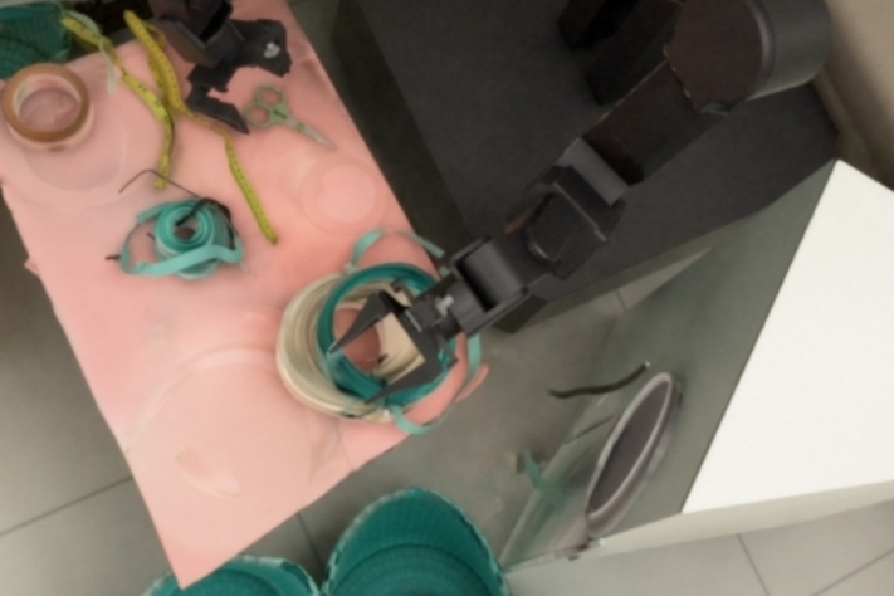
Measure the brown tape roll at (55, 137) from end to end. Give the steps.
True span: about 11.0 cm
Opposite edges: (47, 63), (47, 153)
Span in pixels = 153 - 63 = 90 px
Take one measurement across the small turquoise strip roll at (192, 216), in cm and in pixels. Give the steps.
True span: about 9.3 cm
Opposite edges: (153, 238), (219, 202)
Span in pixels = sqrt((219 - 153)^2 + (238 - 202)^2) = 75 px
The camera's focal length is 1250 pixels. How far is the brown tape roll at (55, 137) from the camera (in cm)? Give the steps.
Depth = focal length * true span / span in pixels = 1250 * 11.0 / 90 = 152.8 cm
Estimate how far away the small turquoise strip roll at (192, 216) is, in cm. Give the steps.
Depth = focal length * true span / span in pixels = 1250 * 9.3 / 75 = 155.0 cm
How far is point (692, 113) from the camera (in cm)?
131.1
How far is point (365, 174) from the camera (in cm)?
164.2
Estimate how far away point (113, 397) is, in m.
1.487
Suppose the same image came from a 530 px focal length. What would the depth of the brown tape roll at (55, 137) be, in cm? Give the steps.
Depth = focal length * true span / span in pixels = 530 * 11.0 / 90 = 64.8 cm
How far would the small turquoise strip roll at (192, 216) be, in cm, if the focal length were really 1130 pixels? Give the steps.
Depth = focal length * true span / span in pixels = 1130 * 9.3 / 75 = 140.1 cm
